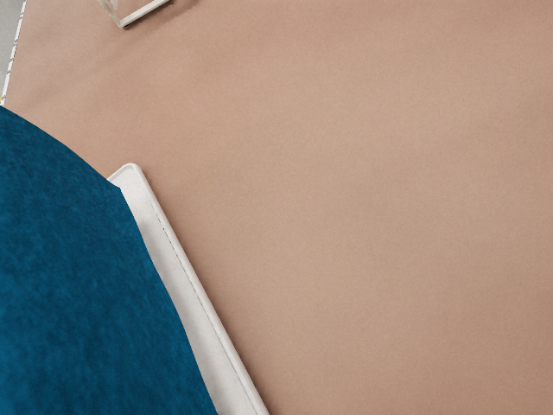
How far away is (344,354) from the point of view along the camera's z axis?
0.18 m

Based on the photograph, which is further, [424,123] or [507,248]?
[424,123]

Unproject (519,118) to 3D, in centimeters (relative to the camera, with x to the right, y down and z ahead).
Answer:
(12.9, -4.7, 20.0)

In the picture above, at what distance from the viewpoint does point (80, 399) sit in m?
0.11

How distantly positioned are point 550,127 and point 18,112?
0.49 metres

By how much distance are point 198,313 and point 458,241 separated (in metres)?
0.14

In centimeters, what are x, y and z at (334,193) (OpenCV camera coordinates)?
(3.4, -0.8, 22.2)

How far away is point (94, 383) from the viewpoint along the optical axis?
0.12m

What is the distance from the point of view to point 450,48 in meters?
0.24

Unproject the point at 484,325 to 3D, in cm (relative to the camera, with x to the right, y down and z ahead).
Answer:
(9.0, 5.1, 16.3)

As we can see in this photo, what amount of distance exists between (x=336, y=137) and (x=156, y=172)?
141mm

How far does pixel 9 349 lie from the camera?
107 mm

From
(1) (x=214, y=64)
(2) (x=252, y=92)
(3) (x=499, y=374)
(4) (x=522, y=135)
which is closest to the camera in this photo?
(3) (x=499, y=374)

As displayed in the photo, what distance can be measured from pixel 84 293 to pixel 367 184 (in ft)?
0.50

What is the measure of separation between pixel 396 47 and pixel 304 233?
145 millimetres

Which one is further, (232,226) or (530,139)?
(232,226)

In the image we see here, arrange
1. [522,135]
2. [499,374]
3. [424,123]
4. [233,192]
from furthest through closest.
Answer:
1. [233,192]
2. [424,123]
3. [522,135]
4. [499,374]

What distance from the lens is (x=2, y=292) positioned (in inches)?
4.68

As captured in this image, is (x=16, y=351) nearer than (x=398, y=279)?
Yes

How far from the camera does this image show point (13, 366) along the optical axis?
10.4 centimetres

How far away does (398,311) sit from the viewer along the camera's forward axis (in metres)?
0.18

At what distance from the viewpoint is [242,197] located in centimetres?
24.7

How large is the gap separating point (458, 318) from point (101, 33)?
0.47m
